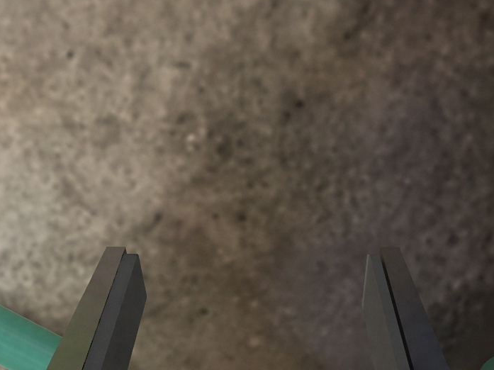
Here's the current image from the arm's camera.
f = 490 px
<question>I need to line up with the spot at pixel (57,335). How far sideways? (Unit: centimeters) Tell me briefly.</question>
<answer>Approximately 10.4 cm to the left.</answer>
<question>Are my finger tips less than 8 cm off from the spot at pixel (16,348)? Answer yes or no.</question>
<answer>No</answer>
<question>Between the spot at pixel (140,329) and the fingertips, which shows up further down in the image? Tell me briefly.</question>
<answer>The spot at pixel (140,329) is further down in the image.</answer>
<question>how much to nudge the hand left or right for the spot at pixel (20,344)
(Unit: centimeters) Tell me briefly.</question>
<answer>Probably 11.6 cm to the left.</answer>
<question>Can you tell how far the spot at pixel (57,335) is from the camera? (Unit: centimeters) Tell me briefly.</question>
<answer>Close to 24.7 cm.</answer>
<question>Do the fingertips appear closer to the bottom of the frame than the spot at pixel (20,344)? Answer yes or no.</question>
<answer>No.</answer>
